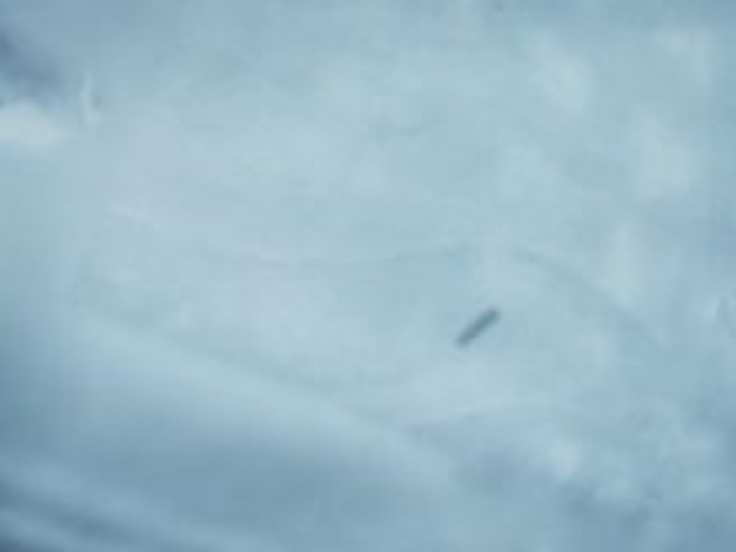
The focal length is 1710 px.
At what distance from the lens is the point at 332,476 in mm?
248

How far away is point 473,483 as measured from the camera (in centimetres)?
24.4

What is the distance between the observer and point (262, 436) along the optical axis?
24.9 cm

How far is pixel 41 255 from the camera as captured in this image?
9.86 inches

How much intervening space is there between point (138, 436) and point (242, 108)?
51 millimetres

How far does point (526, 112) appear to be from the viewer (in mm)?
237

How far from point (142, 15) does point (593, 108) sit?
6.5cm

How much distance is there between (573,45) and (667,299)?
3.7 cm

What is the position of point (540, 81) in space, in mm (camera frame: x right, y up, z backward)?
(24, 27, -236)

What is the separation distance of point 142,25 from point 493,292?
63mm

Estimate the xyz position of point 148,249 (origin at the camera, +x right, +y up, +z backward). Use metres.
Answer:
(-0.032, 0.004, -0.248)

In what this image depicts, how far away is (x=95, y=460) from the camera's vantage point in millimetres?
253

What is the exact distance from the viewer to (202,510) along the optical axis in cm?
25.1

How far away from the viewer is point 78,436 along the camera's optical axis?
253mm

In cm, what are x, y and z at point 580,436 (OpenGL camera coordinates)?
(3.0, -2.3, -24.1)

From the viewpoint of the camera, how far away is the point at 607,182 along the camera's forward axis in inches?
9.30
